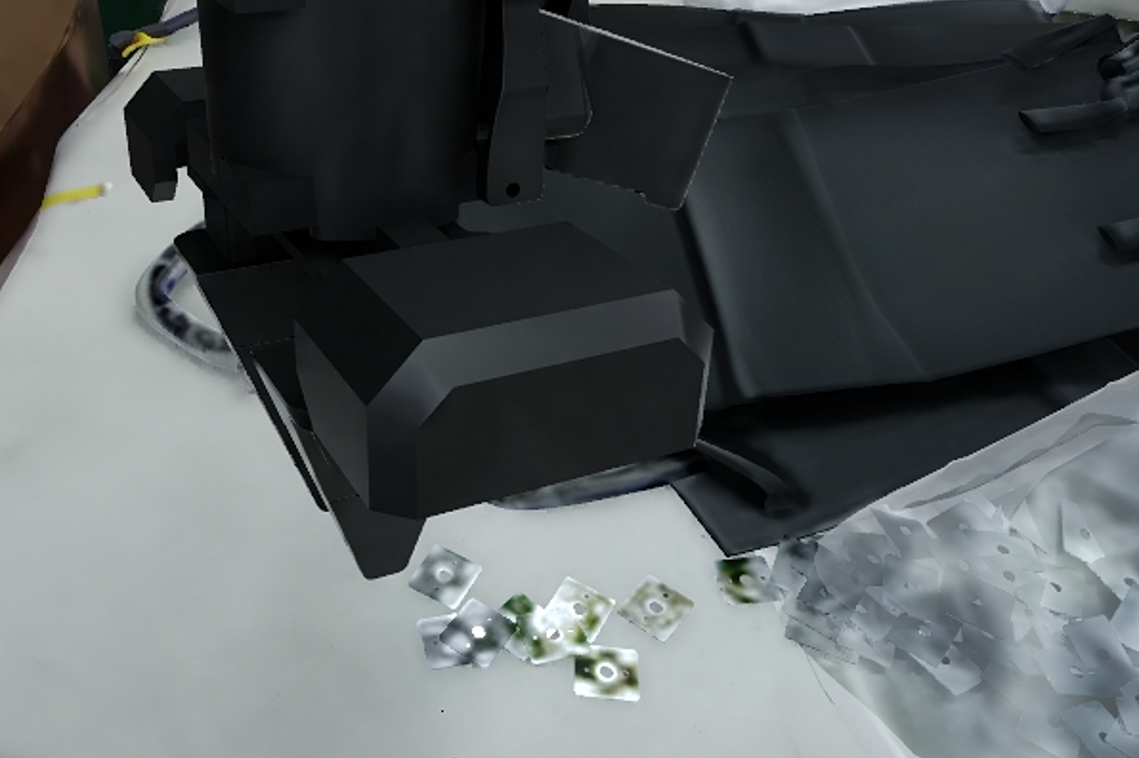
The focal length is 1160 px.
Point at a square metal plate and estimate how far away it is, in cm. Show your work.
Position in the image: (654, 627)
Opposite edges: (632, 592), (680, 623)
Apparent span = sqrt((680 - 632)^2 + (623 - 592)^2) = 57 px
True span: about 2.1 cm
Distance from the camera = focal length * true span / apparent span = 1160 * 2.1 / 57 = 42.7 cm
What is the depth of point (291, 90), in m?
0.213
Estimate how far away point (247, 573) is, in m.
0.436
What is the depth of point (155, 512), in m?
0.454
